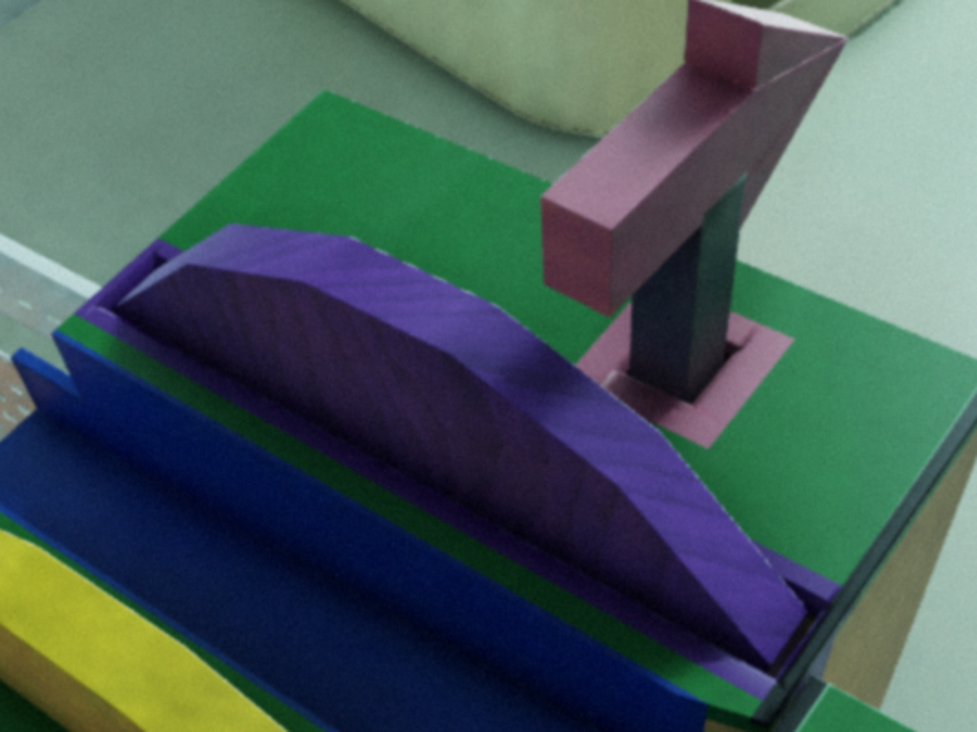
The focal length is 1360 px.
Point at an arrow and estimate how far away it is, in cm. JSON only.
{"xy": [681, 257], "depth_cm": 17.3}
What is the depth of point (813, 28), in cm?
16.9
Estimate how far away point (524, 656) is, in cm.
18.9
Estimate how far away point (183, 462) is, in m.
0.22
